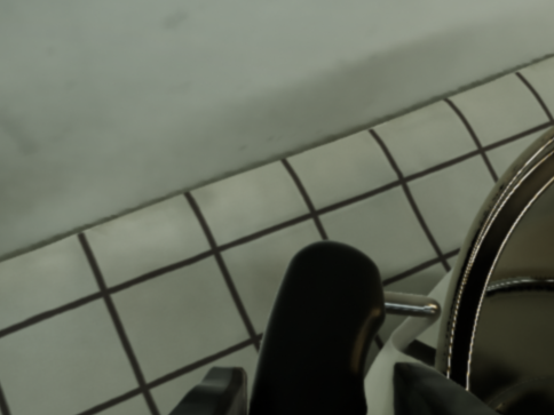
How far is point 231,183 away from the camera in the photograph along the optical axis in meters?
0.304

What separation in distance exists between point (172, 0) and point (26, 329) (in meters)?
0.141

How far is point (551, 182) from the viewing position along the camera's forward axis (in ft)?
0.622

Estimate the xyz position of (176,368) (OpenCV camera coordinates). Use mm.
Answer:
(-38, 62, 268)

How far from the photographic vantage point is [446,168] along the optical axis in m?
0.331

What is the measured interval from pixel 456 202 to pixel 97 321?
17.0 cm

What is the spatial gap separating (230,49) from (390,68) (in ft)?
0.323

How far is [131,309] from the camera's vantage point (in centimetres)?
27.1

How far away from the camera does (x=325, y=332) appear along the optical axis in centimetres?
12.2

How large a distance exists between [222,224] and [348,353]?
0.175m

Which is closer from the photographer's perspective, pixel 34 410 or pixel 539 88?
pixel 34 410

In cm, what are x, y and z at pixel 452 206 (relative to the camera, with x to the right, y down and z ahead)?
(8.2, -0.1, 32.6)

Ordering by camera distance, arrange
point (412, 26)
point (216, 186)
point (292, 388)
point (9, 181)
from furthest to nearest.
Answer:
point (216, 186) > point (412, 26) > point (9, 181) > point (292, 388)

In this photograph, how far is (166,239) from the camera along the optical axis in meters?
0.284

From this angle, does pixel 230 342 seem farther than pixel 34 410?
Yes

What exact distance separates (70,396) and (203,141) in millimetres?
107

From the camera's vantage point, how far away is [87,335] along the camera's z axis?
264 millimetres

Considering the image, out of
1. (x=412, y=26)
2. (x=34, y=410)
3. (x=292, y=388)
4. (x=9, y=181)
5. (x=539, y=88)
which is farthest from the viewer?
(x=539, y=88)

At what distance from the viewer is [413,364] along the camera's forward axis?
0.117 meters

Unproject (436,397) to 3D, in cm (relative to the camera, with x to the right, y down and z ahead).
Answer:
(2.3, 2.7, 10.0)

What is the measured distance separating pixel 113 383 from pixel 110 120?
0.330 feet

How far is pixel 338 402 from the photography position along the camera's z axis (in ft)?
0.384

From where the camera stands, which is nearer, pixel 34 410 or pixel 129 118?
pixel 129 118
